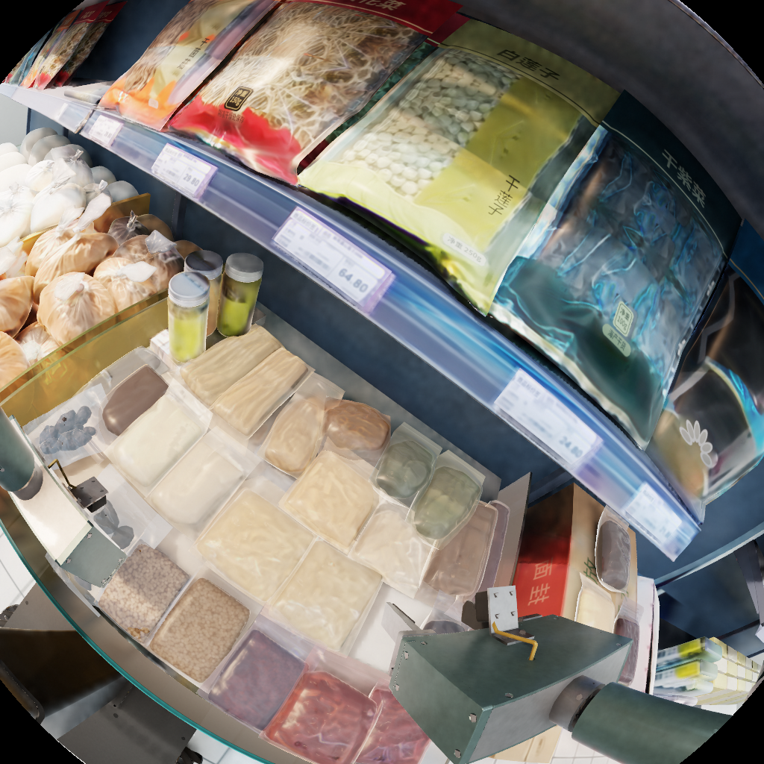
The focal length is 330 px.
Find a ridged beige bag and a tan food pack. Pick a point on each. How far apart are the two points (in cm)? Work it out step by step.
Ridged beige bag: at (203, 372), depth ≈ 45.2 cm
Tan food pack: at (350, 501), depth ≈ 42.9 cm
Offset in the image plane ≈ 28.5 cm
Depth offset = 45.2 - 42.9 = 2.3 cm
Distance = √(offset in the image plane² + depth offset²) = √(28.5² + 2.3²) = 28.6 cm
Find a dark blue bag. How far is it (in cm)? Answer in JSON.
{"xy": [653, 248], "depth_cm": 19.5}
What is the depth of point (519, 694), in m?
0.099
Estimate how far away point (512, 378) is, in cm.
22.9
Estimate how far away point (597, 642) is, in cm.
14.5
